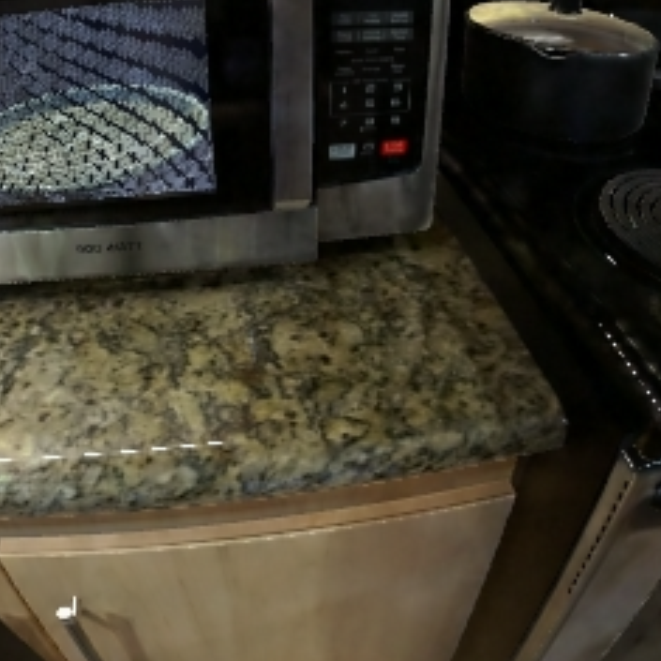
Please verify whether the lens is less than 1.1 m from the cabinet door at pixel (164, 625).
yes
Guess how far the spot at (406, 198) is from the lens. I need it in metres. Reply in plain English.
Somewhere near 0.52 m.
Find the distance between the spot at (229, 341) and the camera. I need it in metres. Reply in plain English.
I'd estimate 0.48 m.
